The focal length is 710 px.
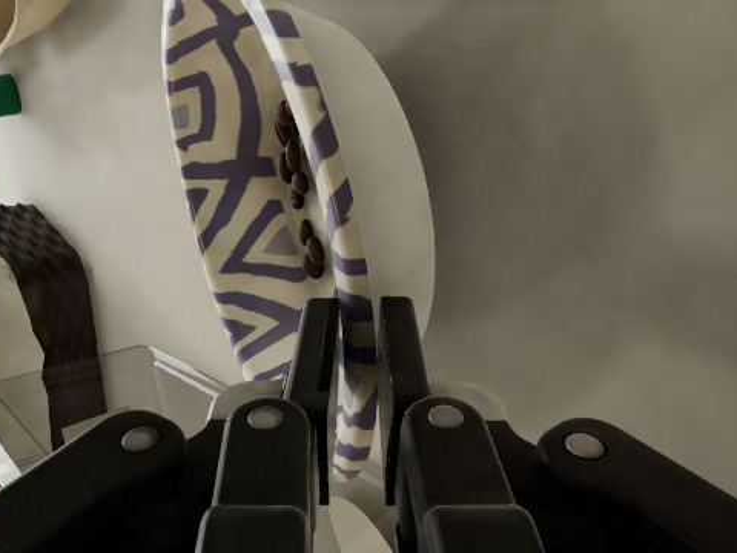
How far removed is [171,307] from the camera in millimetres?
388

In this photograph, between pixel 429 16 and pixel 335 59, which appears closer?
pixel 335 59

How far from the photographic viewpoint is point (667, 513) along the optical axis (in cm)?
8.7

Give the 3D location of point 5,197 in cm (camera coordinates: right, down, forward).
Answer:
(-33.6, -7.3, 63.8)

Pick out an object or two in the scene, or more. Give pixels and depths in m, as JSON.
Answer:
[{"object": "lined basket", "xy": [42, 317], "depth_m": 0.482}]

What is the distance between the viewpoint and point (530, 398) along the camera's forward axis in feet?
0.644

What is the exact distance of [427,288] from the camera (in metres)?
0.170

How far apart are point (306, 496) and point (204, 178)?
0.182 metres

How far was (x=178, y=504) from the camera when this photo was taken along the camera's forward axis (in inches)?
3.66

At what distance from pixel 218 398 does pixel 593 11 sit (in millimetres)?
110

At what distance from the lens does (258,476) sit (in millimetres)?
88

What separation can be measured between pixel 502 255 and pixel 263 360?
0.311 feet

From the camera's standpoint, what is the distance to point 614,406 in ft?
0.575

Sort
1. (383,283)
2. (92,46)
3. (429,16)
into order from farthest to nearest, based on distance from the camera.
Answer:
(92,46) → (429,16) → (383,283)

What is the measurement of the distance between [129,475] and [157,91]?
0.268 m

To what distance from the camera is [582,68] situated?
15.6 centimetres

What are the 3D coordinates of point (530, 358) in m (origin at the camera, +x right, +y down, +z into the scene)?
(0.043, 0.022, 0.192)

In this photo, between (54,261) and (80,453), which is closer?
(80,453)
